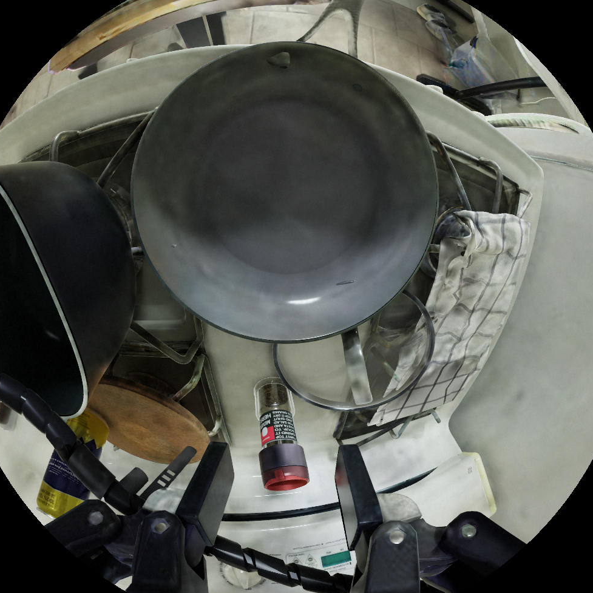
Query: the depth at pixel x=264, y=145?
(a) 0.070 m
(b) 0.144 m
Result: (b)
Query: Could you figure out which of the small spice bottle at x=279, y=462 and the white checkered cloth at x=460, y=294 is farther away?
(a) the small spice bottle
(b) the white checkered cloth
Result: (b)
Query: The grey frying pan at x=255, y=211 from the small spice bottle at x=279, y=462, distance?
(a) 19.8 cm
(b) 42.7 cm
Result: (a)
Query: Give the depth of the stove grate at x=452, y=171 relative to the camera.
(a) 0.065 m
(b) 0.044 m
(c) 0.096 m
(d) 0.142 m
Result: (d)
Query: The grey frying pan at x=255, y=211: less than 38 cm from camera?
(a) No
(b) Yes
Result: (b)
